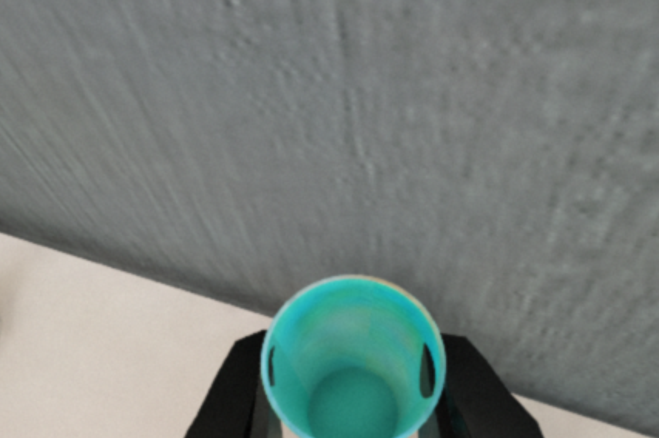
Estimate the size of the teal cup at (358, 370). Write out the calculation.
Real span ≈ 4.0 cm
Edges: (288, 300), (418, 429)
Span in the image = sqrt((418 - 288)^2 + (429 - 300)^2) = 183 px
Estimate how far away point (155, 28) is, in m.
0.10
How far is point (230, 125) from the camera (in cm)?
11.7
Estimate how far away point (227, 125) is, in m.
0.12
